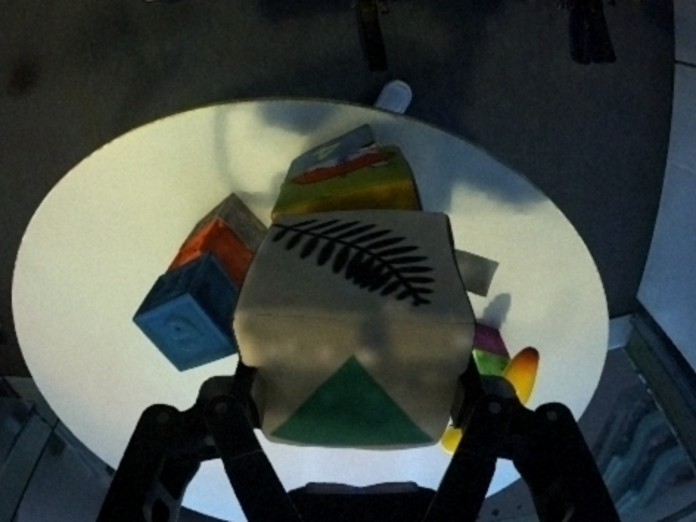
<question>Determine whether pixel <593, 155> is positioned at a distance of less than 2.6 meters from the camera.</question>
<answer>Yes.</answer>
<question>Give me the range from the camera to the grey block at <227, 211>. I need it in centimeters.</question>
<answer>Roughly 33 centimeters.</answer>
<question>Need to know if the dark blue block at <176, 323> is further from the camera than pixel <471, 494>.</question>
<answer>Yes.</answer>
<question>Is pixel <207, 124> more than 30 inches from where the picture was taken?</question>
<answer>No.</answer>
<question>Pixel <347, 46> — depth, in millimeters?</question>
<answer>Roughly 916 millimeters.</answer>
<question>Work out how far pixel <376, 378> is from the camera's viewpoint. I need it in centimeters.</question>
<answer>Roughly 12 centimeters.</answer>
